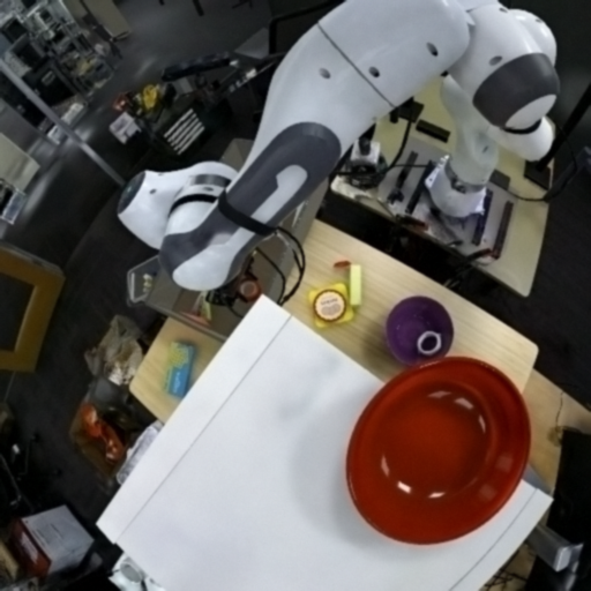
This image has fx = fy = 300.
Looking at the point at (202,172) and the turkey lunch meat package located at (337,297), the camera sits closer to the point at (202,172).
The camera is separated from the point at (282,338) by 28.2 centimetres.
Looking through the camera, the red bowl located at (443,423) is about 23.5 centimetres away.
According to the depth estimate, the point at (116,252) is 192.9 centimetres from the camera.
